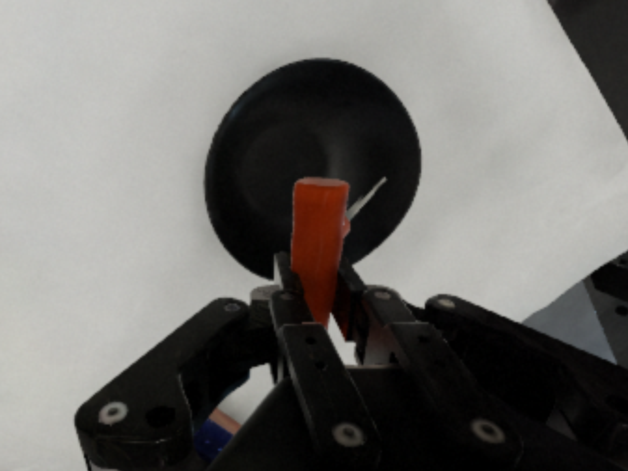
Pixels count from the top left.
(1) The orange hex key at pixel column 315, row 207 vs pixel column 323, row 161, which is nearer the lens?
Solution: orange hex key at pixel column 315, row 207
(2) Length of the straight line joining pixel column 455, row 369 and the orange hex key at pixel column 315, row 207? Use cm.
Solution: 6.7
(3) Ranking pixel column 129, row 220 and pixel column 455, row 369 by distance from the camera, which comes out farther?
Solution: pixel column 129, row 220
(4) What depth does the camera see pixel column 591, row 350 at? Use cm.
Solution: 88.3
(5) Is pixel column 47, row 218 nearer to the camera than pixel column 593, row 88, or the other way round?
Solution: pixel column 47, row 218
(6) What depth does the camera see pixel column 90, row 17 at? Use cm.
Solution: 24.4
